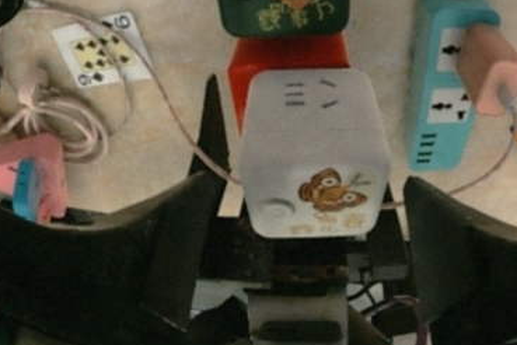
Teleop here, how wide is the white cube socket at pixel (334,131) so I can set the jaws? Round it. The white cube socket at pixel (334,131): about 5 centimeters.
How much distance separates the camera from the pink plug at pixel (491,89)? Round it. Looks like 18 centimeters.
how long is the white cube socket at pixel (334,131) actually, not in the image
Round it. That's around 8 centimeters.
Which is the closer of the two, the teal socket strip at pixel (433,76) or the white cube socket at pixel (334,131)? The white cube socket is closest.
